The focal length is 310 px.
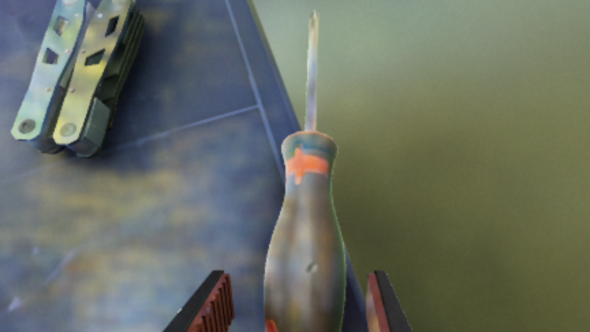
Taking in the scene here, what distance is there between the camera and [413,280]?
2.635 feet

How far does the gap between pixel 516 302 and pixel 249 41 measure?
36.92 inches

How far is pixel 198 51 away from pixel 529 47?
1.32 metres

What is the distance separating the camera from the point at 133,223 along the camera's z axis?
0.18 m

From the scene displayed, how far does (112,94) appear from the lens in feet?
0.69

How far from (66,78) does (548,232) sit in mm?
1095

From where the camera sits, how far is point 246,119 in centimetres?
20.4

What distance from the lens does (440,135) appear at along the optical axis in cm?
99.2

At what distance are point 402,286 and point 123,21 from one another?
828 mm

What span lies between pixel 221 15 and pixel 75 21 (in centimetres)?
8.7

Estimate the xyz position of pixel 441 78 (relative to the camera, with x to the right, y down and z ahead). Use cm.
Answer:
(52.8, -29.2, 109.0)

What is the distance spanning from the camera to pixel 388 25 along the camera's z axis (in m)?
1.22

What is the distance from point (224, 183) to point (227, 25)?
0.12 metres

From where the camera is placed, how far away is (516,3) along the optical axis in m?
1.21

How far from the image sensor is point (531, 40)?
1.12 m

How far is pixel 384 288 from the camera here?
4.33 inches

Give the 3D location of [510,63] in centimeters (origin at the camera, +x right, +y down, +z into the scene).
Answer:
(78.0, -35.3, 108.7)

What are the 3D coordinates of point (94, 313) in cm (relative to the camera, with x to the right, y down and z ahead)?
(-9.9, 7.7, 16.2)
